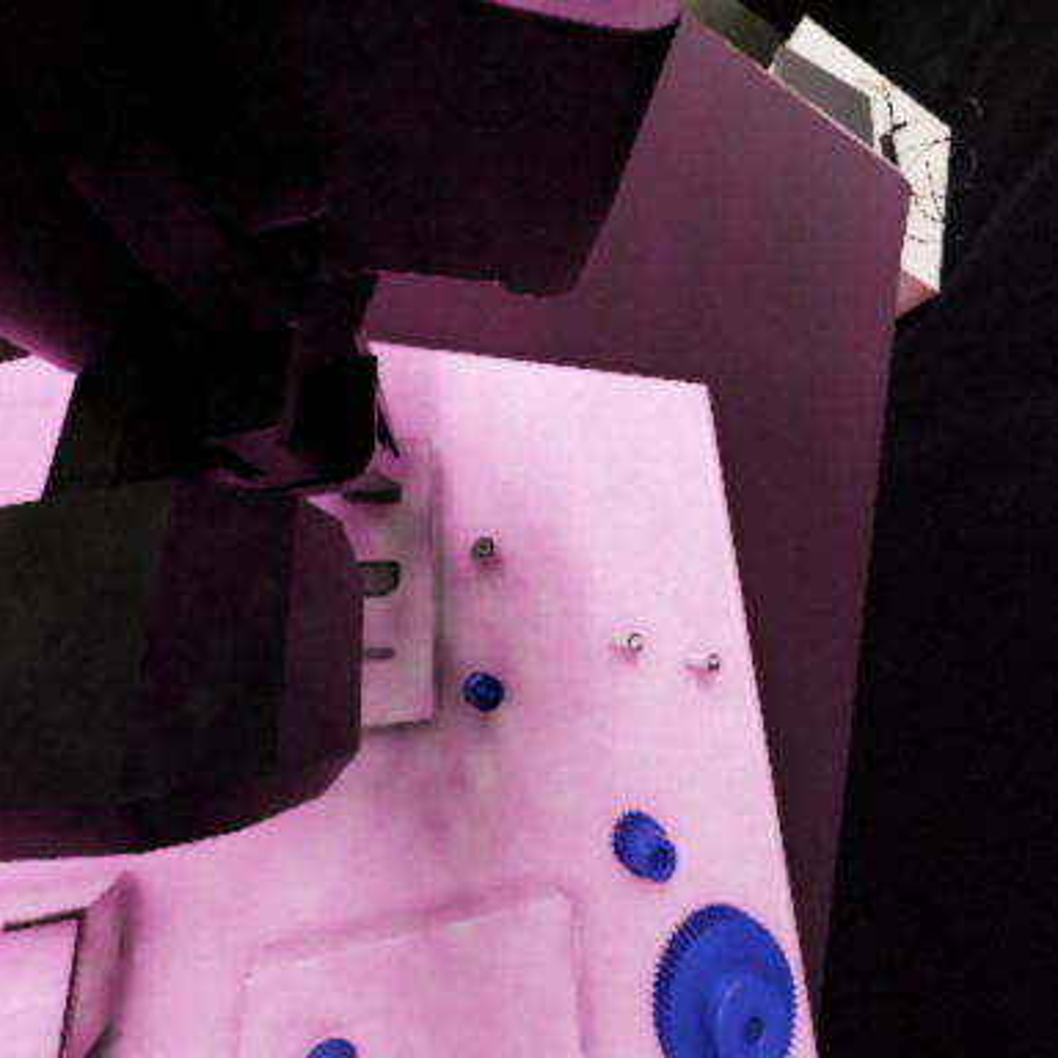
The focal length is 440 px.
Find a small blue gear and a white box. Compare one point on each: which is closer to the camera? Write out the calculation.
Small blue gear: pixel (648, 838), depth: about 17.2 cm
White box: pixel (825, 48), depth: about 84.0 cm
Comparison: 17.2 < 84.0
Answer: small blue gear
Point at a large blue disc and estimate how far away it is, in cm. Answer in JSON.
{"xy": [714, 946], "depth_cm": 17.8}
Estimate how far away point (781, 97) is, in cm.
37.1
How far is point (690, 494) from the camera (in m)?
0.239
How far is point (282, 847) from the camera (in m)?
0.154
